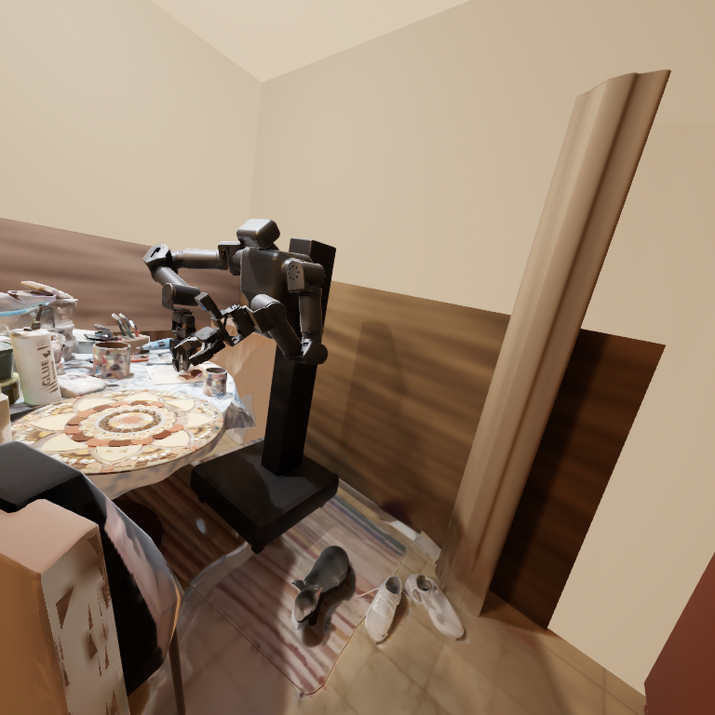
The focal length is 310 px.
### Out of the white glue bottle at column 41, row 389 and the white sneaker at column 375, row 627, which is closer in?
The white glue bottle

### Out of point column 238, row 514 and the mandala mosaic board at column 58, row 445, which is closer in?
The mandala mosaic board at column 58, row 445

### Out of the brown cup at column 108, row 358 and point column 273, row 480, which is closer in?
The brown cup at column 108, row 358

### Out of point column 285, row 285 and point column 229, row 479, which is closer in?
Point column 285, row 285

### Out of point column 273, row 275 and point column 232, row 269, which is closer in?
Point column 273, row 275

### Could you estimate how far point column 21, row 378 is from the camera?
87 cm

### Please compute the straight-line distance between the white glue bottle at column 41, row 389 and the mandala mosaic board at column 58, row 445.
28 cm

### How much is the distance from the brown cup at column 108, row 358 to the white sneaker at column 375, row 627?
141 cm

